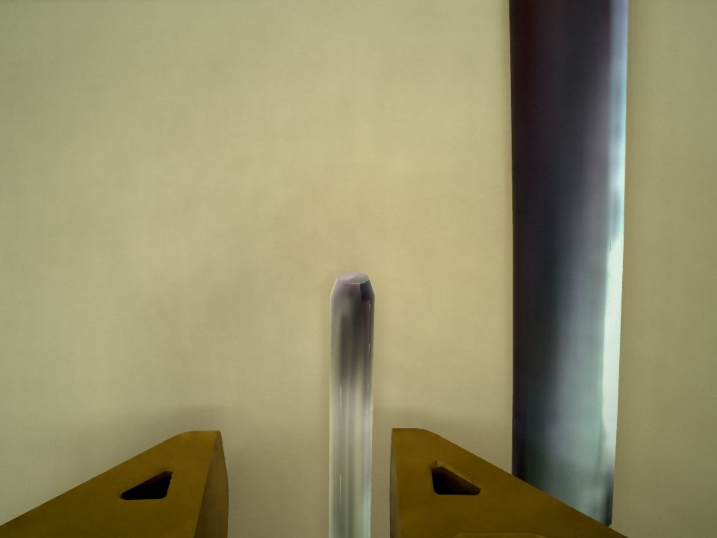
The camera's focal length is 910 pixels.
From the camera, how far is the surface at (364, 489)?
A. 220 millimetres
B. 106 millimetres
B. 106 millimetres

How far is the surface at (340, 374) from where the picture was taken?
A. 57 millimetres
B. 102 millimetres
B. 102 millimetres

What's the distance to the surface at (348, 323) from the camera position?
A. 100 millimetres
B. 179 millimetres
A. 100 millimetres

What is the distance between the camera and the surface at (354, 317)?
A. 100 millimetres
B. 56 millimetres
C. 178 millimetres
D. 31 millimetres
A. 100 millimetres

how far between the surface at (348, 323) and the surface at (529, 125)
A. 14 millimetres
B. 28 millimetres
B. 28 millimetres

